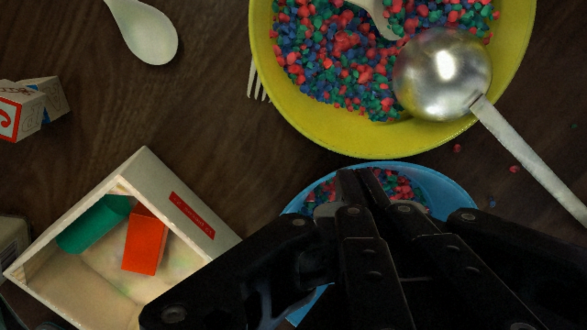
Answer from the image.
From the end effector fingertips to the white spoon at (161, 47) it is two hundred three millimetres.
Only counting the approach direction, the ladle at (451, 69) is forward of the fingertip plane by eighty-seven millimetres.
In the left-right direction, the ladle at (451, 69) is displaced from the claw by seventy-six millimetres to the right.
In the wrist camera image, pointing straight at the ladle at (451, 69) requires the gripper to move up.
